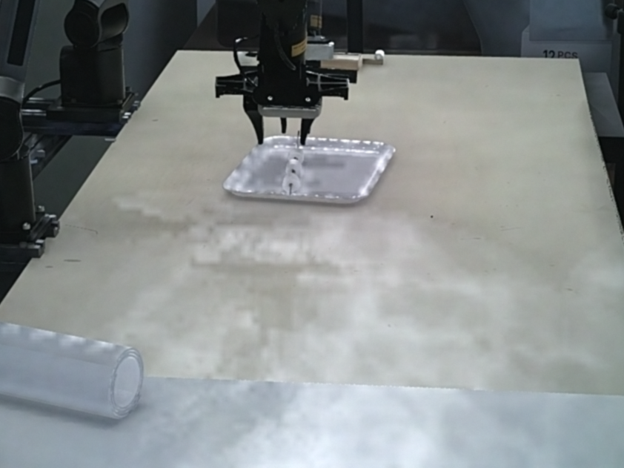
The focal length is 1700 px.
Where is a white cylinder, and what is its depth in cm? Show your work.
Pixel: (90, 370)
Edge pixels: (14, 396), (29, 327)
Apparent size = √((29 − 14)² + (396 − 327)²) = 71 px
Actual size ≈ 6.6 cm
Distance from the camera = focal length × actual size / apparent size = 1700 × 6.6 / 71 = 158.0 cm
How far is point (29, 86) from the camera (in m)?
3.911
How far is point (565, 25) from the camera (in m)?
3.595
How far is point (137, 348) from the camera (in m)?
1.737
